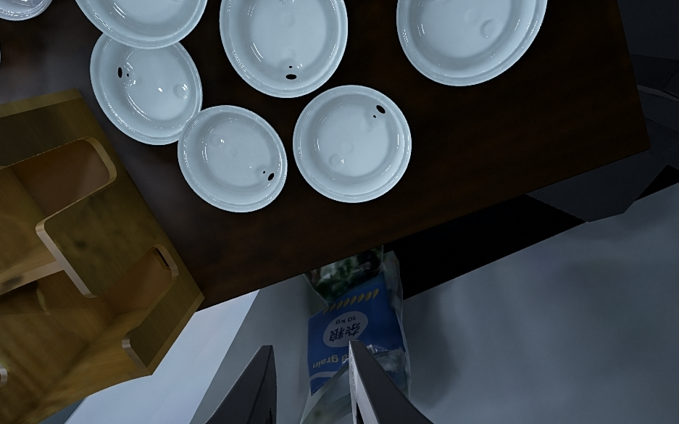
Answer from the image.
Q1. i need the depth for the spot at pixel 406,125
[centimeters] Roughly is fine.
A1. I'd estimate 30 centimeters.

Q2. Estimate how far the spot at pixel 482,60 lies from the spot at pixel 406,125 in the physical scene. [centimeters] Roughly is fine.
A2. Somewhere around 7 centimeters.

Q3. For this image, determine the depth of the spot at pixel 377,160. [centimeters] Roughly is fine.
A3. Its depth is about 33 centimeters.

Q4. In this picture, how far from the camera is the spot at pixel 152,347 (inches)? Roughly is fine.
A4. 13 inches.

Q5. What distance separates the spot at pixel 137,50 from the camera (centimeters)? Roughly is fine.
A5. Maybe 32 centimeters.

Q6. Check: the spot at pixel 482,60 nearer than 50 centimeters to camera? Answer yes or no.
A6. yes

